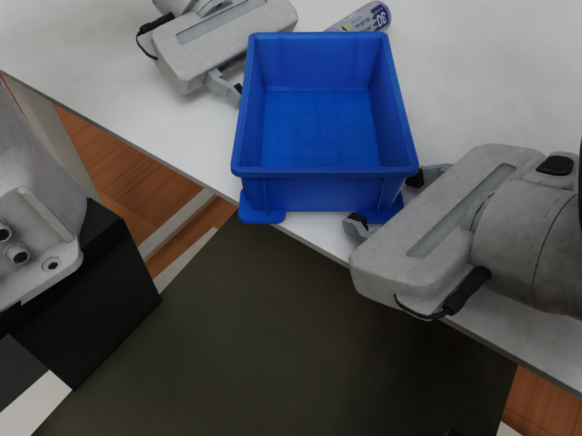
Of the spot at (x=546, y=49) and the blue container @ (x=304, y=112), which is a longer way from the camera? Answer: the spot at (x=546, y=49)
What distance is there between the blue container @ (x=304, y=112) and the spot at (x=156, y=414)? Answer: 386 mm
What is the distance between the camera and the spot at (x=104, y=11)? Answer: 730 mm
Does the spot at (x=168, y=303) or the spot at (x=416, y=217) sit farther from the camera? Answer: the spot at (x=168, y=303)
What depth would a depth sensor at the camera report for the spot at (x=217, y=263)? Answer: 623 mm
